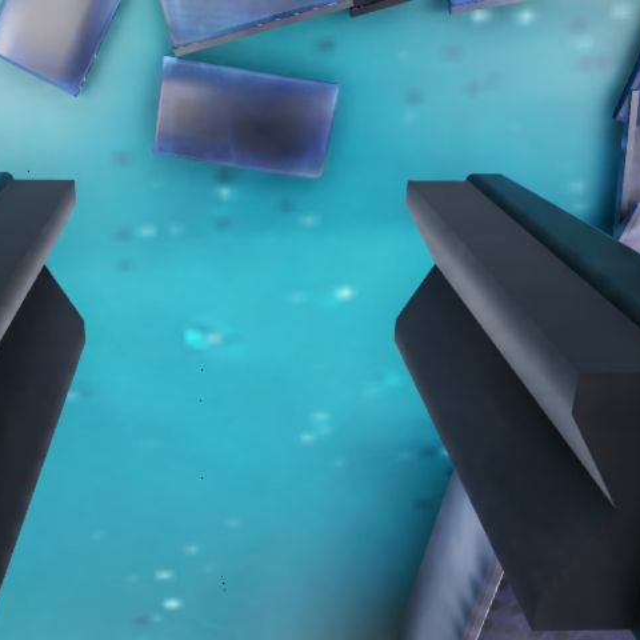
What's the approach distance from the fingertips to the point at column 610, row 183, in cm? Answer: 3.4 centimeters
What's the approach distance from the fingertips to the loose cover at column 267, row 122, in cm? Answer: 3.1 centimeters
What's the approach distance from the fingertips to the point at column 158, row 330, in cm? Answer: 3.5 centimeters
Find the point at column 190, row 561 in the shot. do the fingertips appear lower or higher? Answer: Higher
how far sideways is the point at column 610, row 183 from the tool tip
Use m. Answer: 0.063 meters right
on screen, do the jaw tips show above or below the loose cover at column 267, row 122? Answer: Below
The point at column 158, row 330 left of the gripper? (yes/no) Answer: Yes
